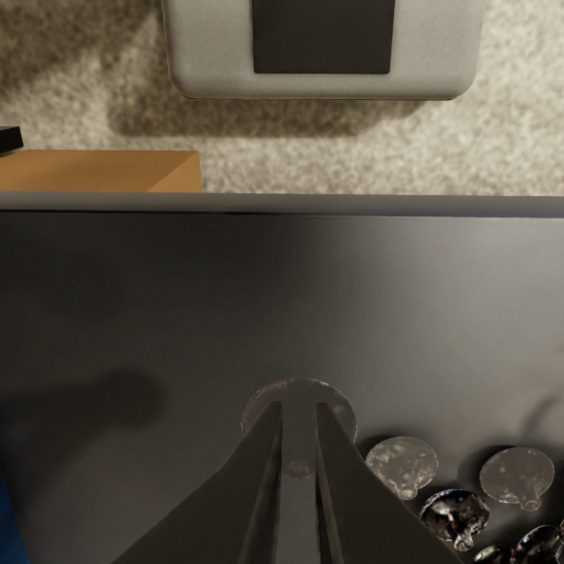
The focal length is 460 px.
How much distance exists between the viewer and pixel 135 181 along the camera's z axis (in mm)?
674

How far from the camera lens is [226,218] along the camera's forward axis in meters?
0.158

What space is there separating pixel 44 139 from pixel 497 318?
3.188ft

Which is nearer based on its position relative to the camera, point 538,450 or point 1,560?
point 538,450

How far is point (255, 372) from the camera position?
0.611 feet

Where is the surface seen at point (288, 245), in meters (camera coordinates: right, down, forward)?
(0.003, -0.013, 0.161)

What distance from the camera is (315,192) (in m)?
0.924

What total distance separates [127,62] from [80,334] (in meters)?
0.809

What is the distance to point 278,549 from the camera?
0.763 feet

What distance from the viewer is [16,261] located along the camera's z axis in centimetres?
17.0

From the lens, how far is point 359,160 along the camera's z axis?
0.890 metres

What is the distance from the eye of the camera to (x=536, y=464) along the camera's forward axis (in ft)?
0.620

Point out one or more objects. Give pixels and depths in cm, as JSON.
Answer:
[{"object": "knob", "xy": [408, 467], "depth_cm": 18.9}]

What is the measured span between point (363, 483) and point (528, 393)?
14.0cm

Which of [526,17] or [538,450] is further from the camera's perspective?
[526,17]

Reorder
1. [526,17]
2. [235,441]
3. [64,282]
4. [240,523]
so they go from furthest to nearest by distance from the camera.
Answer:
[526,17], [235,441], [64,282], [240,523]

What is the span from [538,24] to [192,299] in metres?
0.895

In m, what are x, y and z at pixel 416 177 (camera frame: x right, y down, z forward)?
(0.272, -0.212, 0.898)
